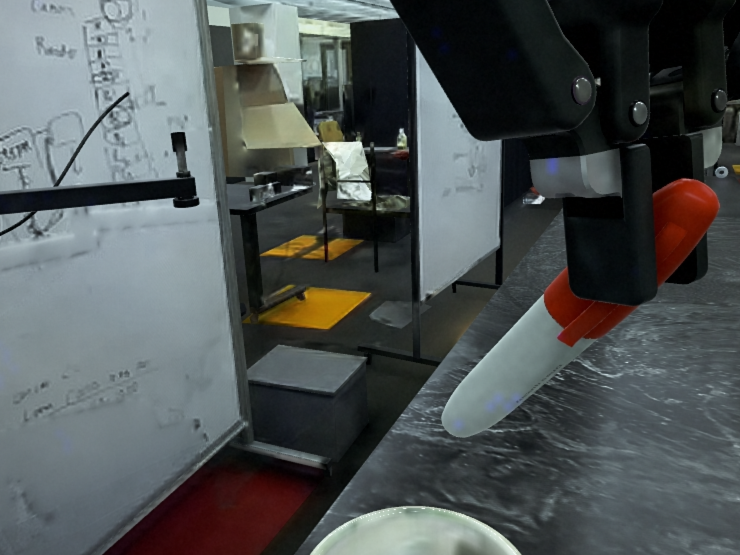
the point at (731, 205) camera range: 128.6 cm.
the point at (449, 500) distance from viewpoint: 43.4 cm.
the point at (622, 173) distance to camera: 14.2 cm.
